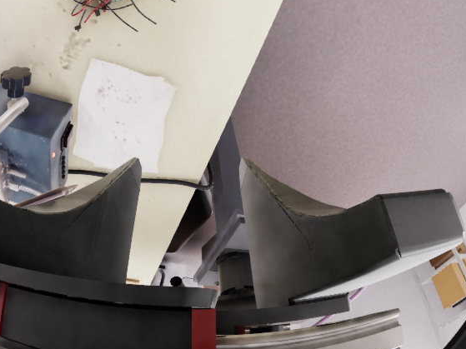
- Would a 10 centimeters advance of the TCP along its approach vector fall short of the black power cable at (204, 187)? Return a boolean.
= false
- From fingertips to the white paper tissue at (104, 133), what's the distance, in cm? Just the number.
= 17.1
- Tool tip moves 10 centimeters along its heading. Still short of pixel (55, 162) afterwards? Return a boolean.
= false
- Along the viewing direction, how far away is pixel (82, 33), in cm? Just the number.
= 21.6
- Is the black power cable at (204, 187) to the gripper's left or to its right?
= right
